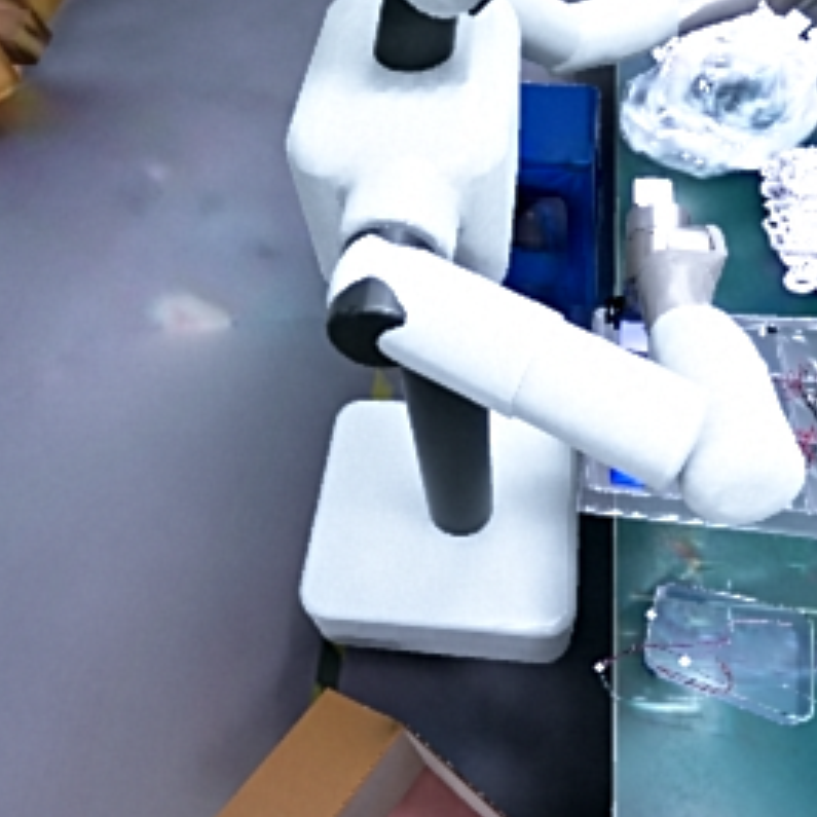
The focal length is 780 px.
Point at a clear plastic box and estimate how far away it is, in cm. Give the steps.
Pixel: (769, 652)
Endpoints: (647, 614), (813, 675)
Apparent size = √((813 - 647)² + (675 - 614)²) = 177 px
Real size ≈ 19.1 cm
Depth = focal length × real size / apparent size = 780 × 19.1 / 177 = 84.2 cm
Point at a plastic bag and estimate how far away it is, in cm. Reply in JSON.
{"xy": [707, 124], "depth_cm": 129.5}
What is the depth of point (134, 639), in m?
1.705
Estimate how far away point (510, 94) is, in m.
0.712
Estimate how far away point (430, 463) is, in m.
1.272
